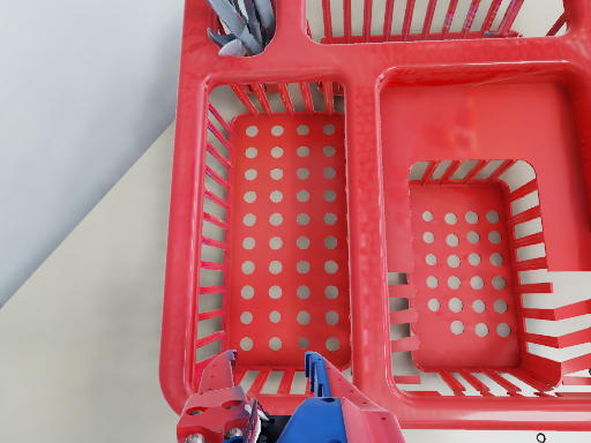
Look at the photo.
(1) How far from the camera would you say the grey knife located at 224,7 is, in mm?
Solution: 239
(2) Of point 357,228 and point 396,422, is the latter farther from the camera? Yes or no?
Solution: no
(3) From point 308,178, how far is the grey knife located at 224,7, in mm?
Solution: 129
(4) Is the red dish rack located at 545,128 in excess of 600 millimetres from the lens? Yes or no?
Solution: no
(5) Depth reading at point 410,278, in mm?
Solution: 276
